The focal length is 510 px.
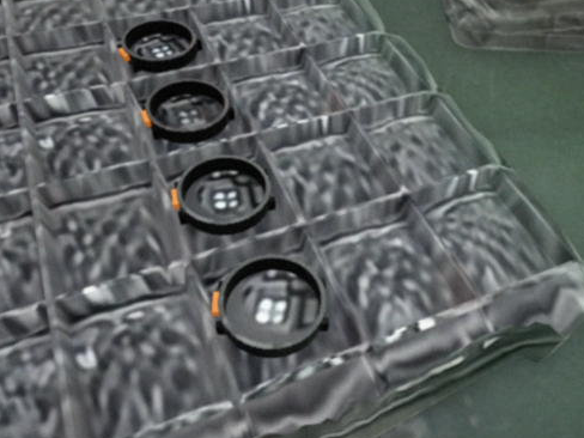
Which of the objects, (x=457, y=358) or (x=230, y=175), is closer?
(x=457, y=358)

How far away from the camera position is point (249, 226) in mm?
255

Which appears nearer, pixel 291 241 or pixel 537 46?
pixel 291 241

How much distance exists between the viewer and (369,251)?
0.253 m

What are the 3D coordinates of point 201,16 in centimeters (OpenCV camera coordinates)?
(-6.4, -14.5, 37.4)

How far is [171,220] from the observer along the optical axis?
249 millimetres

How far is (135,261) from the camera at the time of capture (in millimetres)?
247

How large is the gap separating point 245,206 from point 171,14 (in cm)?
17.9

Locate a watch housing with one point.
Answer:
(204, 186)

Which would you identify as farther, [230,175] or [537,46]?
[537,46]

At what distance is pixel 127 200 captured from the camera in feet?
0.888

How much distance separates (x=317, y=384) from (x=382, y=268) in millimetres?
71

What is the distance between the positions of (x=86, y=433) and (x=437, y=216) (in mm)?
190

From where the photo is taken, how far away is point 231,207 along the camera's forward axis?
265mm

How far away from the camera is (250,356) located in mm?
218

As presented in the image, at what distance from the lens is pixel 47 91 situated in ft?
1.060

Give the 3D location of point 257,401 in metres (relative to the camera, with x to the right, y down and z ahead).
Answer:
(-0.013, 0.070, 0.196)

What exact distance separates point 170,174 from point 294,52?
0.408 ft
